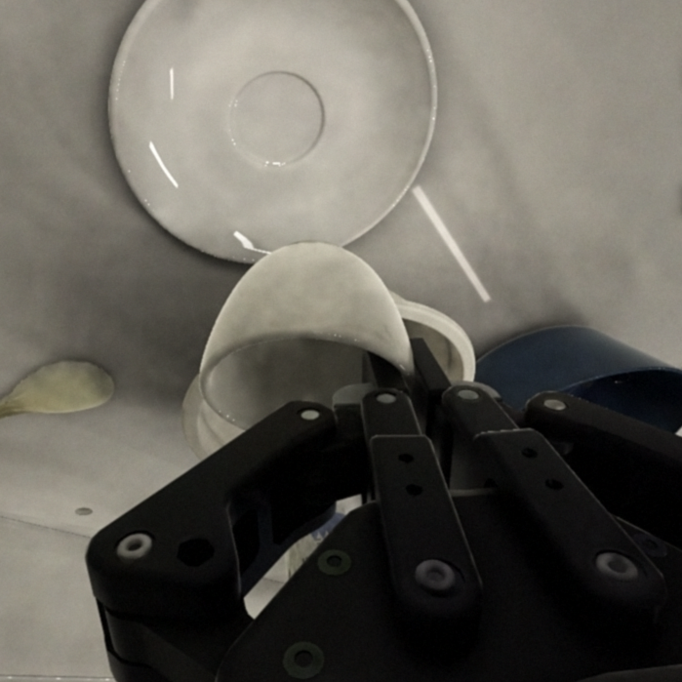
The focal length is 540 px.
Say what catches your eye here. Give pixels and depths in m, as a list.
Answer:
- cream spoon (94, 385): 0.295 m

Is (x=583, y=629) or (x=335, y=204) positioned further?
(x=335, y=204)

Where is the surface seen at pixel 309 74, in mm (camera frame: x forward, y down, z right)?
(202, -98, -12)

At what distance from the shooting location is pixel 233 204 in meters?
0.232

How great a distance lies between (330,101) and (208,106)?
1.83 inches

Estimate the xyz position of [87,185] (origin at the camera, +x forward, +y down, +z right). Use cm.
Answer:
(21.9, -6.3, -10.3)

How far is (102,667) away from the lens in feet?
1.253

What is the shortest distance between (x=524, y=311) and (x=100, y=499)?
326 mm

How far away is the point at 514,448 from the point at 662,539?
4.3 centimetres

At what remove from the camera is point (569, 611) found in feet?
0.247

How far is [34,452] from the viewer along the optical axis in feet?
1.098

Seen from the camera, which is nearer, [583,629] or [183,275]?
[583,629]

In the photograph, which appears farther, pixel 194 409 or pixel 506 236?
pixel 506 236

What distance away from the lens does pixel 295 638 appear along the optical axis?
0.231 feet

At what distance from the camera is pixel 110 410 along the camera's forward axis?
323 mm

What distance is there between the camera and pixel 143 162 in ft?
0.663

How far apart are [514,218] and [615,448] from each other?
200 mm

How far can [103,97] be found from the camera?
197 mm
